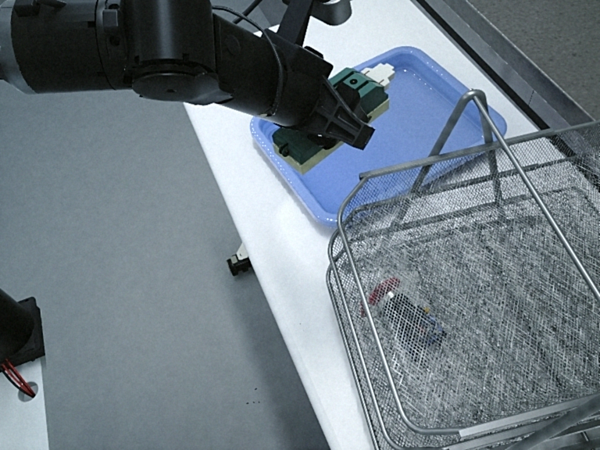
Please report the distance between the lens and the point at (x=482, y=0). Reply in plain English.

0.868 metres from the camera.

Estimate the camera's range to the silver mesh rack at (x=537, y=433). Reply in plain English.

I'd estimate 0.435 metres.

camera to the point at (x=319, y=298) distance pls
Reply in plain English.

That's 0.697 metres.

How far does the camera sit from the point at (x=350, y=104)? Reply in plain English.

Approximately 0.448 metres.

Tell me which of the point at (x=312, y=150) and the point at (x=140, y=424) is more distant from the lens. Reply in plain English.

The point at (x=140, y=424) sits farther back.

